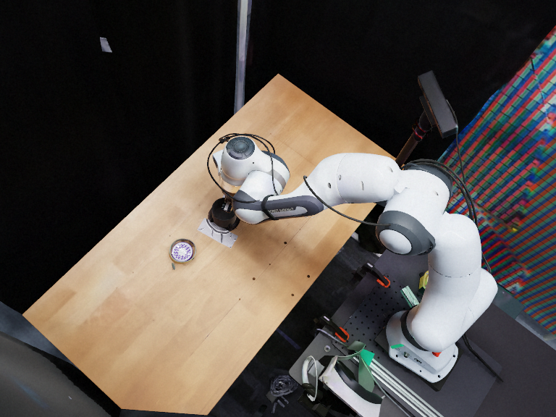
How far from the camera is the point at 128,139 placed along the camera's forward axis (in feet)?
5.680

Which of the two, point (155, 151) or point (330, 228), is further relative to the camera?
point (155, 151)

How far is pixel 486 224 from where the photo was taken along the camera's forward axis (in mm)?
2141

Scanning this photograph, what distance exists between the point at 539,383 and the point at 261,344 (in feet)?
2.873

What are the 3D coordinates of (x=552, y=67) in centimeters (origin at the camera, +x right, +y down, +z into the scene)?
(80.9, -41.4, 147.4)

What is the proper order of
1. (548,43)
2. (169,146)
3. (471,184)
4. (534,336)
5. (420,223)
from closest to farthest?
(420,223) → (548,43) → (534,336) → (471,184) → (169,146)

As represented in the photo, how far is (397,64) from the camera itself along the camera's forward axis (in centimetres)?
163.4

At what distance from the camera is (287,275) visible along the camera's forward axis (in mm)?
1586

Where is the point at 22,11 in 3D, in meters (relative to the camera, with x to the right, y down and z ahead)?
(-0.544, -0.419, 1.067)

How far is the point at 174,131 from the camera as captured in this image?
2.106 metres

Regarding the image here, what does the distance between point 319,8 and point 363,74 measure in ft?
0.900

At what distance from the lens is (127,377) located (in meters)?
1.411

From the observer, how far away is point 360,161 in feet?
3.395

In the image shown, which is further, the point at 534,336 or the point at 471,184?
the point at 471,184

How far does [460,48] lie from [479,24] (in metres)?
0.100

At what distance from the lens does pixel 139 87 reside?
1716mm

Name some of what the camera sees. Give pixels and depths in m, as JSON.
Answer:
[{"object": "white headset", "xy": [370, 405], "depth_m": 1.314}]

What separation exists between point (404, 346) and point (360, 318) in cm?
17.7
